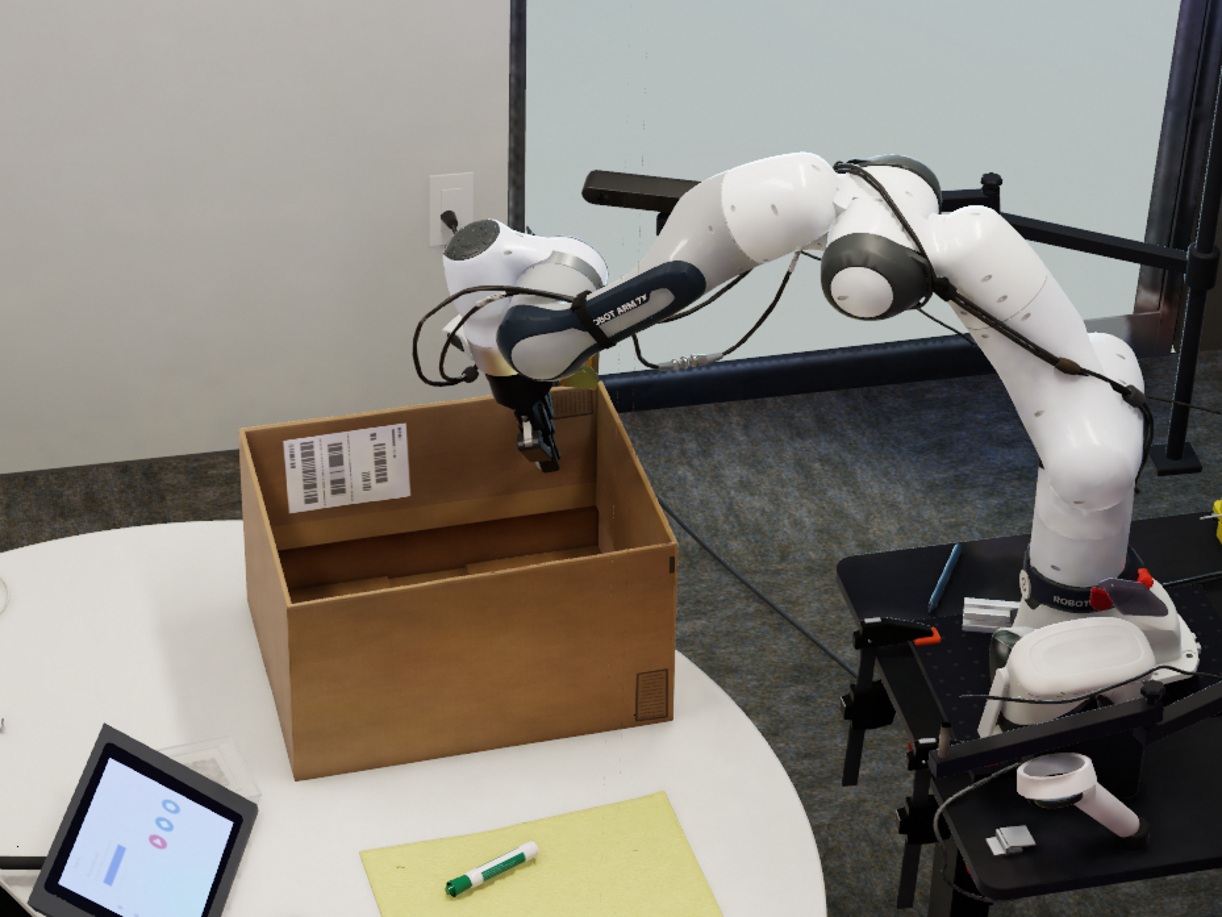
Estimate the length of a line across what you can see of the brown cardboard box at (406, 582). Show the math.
Actual size ≈ 52.5 cm
Opposite edges: (250, 608), (676, 539)
Size in pixels = √((676 − 250)² + (608 − 539)²) = 432 px
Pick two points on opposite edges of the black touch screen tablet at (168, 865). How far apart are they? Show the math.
Actual size ≈ 20.4 cm
Opposite edges: (61, 820), (230, 892)
Size in pixels = √((230 − 61)² + (892 − 820)²) = 184 px
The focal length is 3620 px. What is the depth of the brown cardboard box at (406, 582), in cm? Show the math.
Distance from the camera = focal length × actual size / size in pixels = 3620 × 52.5 / 432 = 439.9 cm
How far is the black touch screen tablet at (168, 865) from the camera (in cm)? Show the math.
Distance from the camera = focal length × actual size / size in pixels = 3620 × 20.4 / 184 = 401.3 cm
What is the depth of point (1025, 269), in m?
3.904
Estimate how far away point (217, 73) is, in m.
5.522
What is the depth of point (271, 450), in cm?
434.8
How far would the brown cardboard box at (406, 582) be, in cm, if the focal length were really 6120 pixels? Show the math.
Distance from the camera = focal length × actual size / size in pixels = 6120 × 52.5 / 432 = 743.8 cm
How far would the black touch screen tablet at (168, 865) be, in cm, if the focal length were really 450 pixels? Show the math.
Distance from the camera = focal length × actual size / size in pixels = 450 × 20.4 / 184 = 49.9 cm
